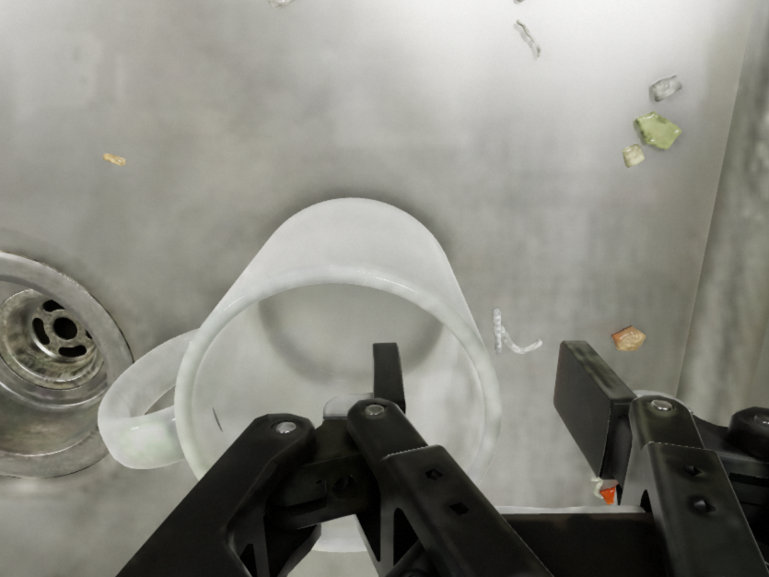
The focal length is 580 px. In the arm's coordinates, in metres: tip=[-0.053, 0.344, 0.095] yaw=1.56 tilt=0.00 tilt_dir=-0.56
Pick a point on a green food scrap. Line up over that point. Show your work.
Green food scrap: at (653, 128)
Where the gripper would land: (443, 289)
Error right in the image ≈ 0.074 m
Error up in the image ≈ 0.063 m
Image right, in the arm's axes = (cos(yaw), sin(yaw)) = (cos(1.56), sin(1.56)) = (0.011, 1.000)
Image up, in the arm's axes = (-sin(yaw), cos(yaw)) = (-1.000, 0.011)
Move = error right · image right + error up · image up = 0.074 · (0.011, 1.000) + 0.063 · (-1.000, 0.011) = (-0.062, 0.075) m
Goal = tip + move = (-0.053, 0.344) + (-0.062, 0.075) = (-0.115, 0.419) m
Length of the move = √((-0.062)² + 0.075²) = 0.097 m
Already lined up (within 0.02 m)? 0.097 ≥ 0.02, so no
